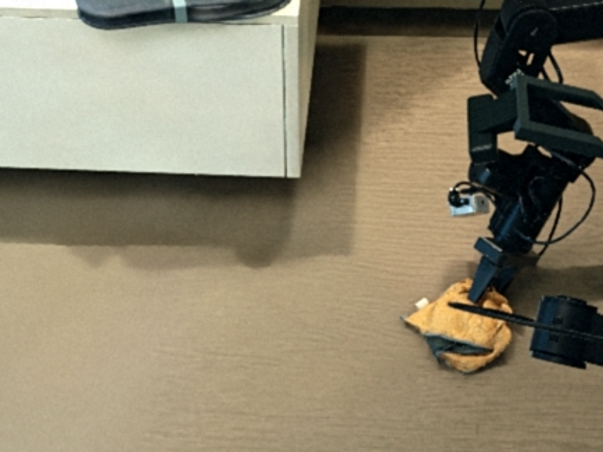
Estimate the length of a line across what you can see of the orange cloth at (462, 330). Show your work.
Real span ≈ 11.3 cm
Endpoints: (436, 300), (489, 361)
Apparent span = √((489 - 436)² + (361 - 300)²) = 81 px
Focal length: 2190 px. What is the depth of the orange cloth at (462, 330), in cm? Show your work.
Depth = focal length · real span / apparent span = 2190 · 11.3 / 81 = 305.5 cm
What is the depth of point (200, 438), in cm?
285.9
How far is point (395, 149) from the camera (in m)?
3.196
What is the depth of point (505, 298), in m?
2.939
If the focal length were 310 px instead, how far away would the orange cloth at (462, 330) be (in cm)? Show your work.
Depth = focal length · real span / apparent span = 310 · 11.3 / 81 = 43.2 cm
